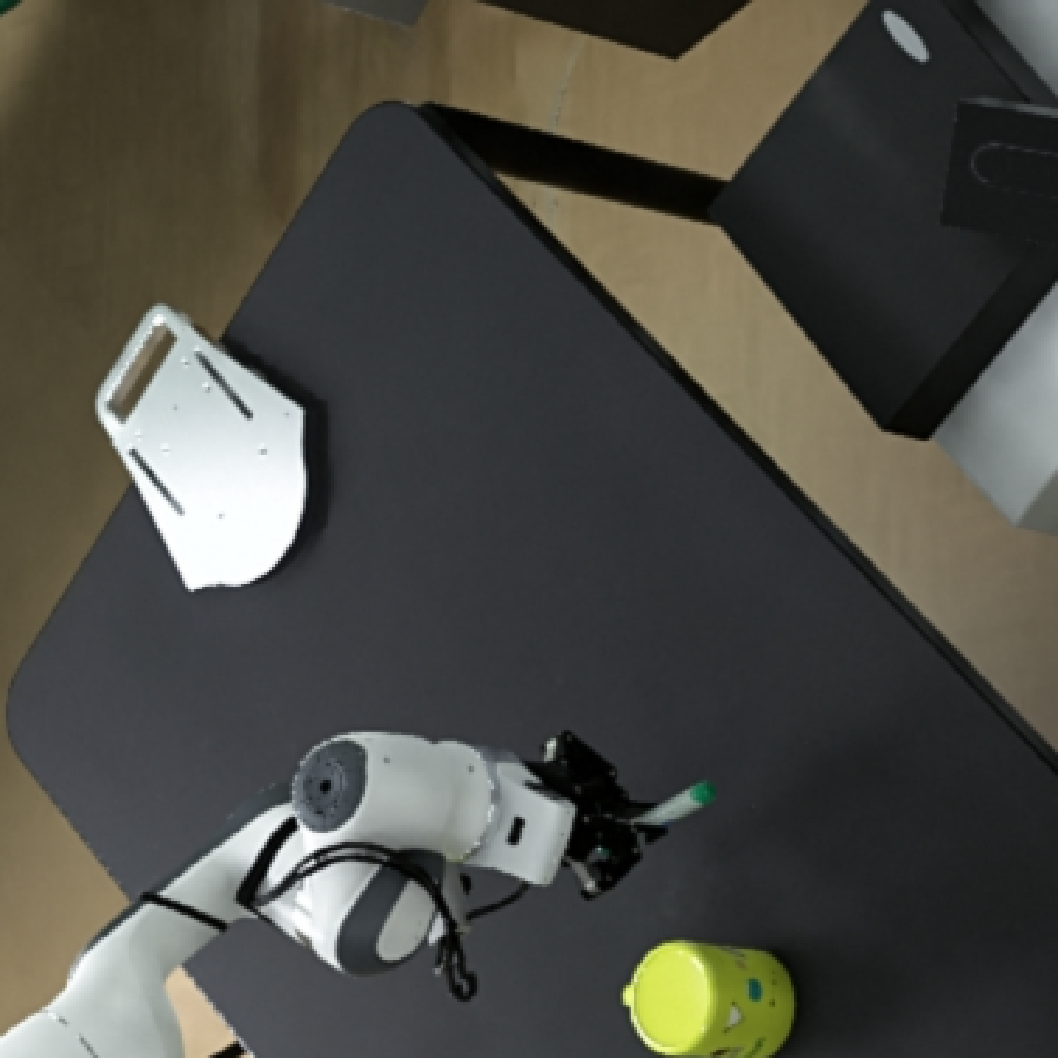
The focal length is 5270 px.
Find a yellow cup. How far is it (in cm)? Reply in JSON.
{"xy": [742, 994], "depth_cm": 395.7}
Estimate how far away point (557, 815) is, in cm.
385.0
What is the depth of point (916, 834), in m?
3.938
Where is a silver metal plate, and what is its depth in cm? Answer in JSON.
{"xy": [251, 506], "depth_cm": 445.9}
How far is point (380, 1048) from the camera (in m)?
4.306
